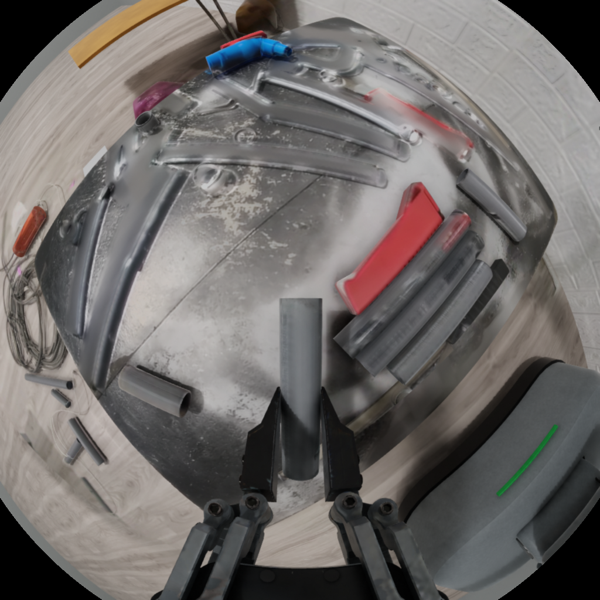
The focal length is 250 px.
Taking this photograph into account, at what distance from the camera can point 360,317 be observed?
0.175 meters

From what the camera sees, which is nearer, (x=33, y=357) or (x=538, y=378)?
(x=538, y=378)

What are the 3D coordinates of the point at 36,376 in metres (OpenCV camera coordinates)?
(-0.790, 0.229, 0.411)

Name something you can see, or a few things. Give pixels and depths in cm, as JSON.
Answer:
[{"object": "short gray pipe", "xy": [466, 176], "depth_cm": 17.2}, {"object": "blue pipe fitting", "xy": [272, 47], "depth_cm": 17.3}, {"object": "red angular handle", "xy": [384, 261], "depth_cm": 17.2}]

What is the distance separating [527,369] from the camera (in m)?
0.379

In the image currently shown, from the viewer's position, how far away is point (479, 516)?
21.3cm

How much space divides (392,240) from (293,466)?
16.4 centimetres

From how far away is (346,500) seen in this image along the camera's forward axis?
6.4 centimetres

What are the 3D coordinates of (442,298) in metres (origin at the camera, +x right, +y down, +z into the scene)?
(0.111, -0.001, 0.170)

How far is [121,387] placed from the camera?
16.6cm

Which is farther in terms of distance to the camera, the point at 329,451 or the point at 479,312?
the point at 479,312

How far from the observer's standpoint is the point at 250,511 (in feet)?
0.202

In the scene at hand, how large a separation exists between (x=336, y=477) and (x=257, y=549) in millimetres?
46

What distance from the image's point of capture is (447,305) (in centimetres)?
17.3

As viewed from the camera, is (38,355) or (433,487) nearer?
(433,487)

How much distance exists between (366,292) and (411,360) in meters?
0.062

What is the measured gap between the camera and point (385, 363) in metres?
0.170
